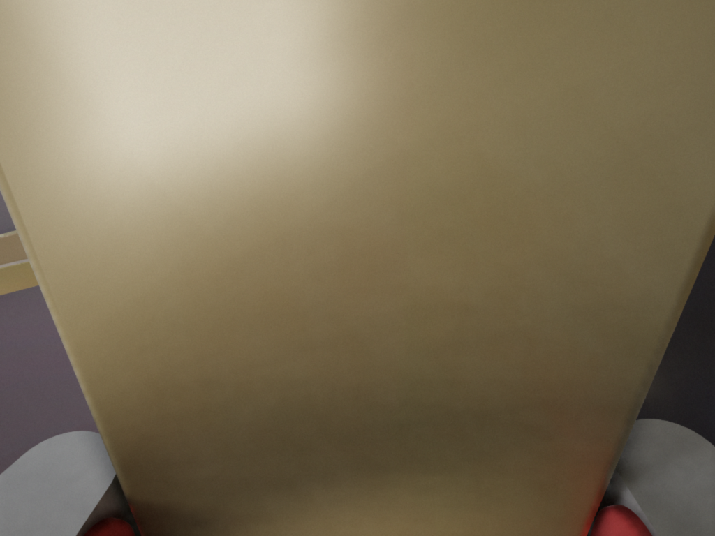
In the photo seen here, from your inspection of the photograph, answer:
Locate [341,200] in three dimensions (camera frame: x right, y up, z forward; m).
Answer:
(-0.002, 0.007, 0.065)

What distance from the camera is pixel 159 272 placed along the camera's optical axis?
2.81 inches

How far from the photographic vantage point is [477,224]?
66mm

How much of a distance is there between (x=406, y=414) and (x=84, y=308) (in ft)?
0.148

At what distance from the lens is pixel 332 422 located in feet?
0.286

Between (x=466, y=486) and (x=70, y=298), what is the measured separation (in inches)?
2.56

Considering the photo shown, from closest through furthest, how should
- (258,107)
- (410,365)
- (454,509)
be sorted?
(258,107), (410,365), (454,509)

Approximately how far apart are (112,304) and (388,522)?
0.060 metres

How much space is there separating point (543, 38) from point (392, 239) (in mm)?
26

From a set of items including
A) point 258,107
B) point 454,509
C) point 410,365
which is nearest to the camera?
point 258,107

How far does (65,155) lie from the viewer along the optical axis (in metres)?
0.062

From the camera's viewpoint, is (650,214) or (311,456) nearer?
(650,214)

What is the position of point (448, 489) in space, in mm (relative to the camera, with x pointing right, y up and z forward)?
(15, -36, 96)

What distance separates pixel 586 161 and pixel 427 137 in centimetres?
1.6

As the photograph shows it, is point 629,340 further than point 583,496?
No

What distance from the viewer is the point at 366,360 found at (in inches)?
3.12

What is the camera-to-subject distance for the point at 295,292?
0.238ft

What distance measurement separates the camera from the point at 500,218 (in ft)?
0.215

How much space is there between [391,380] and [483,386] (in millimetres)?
13

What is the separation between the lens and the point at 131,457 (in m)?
0.093

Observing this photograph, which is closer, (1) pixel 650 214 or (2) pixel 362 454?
(1) pixel 650 214

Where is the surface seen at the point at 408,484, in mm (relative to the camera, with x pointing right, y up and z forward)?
(8, -34, 96)

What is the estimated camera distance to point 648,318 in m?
0.074
